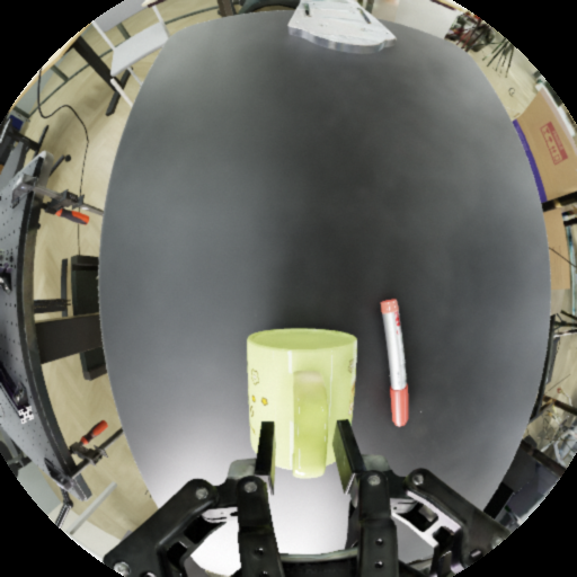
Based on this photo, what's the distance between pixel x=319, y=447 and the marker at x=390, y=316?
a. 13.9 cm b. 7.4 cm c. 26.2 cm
a. 13.9 cm
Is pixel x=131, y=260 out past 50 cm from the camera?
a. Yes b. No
b. No
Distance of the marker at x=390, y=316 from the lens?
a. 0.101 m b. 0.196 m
b. 0.196 m
